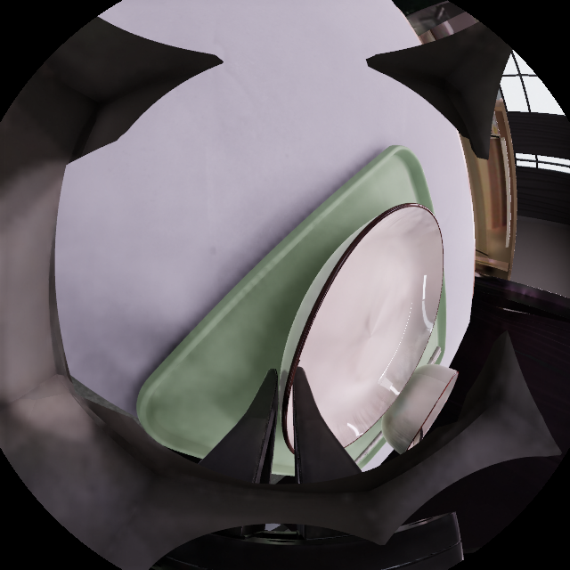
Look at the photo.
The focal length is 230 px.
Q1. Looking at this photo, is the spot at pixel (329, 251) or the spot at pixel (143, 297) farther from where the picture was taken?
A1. spot at pixel (329, 251)

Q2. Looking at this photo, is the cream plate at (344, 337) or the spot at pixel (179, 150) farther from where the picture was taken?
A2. cream plate at (344, 337)

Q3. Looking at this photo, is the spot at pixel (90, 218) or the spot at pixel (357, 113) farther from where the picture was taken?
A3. spot at pixel (357, 113)

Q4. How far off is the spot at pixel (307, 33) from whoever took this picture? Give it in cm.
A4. 8.0

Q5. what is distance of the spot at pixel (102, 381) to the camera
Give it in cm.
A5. 7.4

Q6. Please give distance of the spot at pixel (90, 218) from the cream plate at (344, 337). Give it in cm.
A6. 14.3

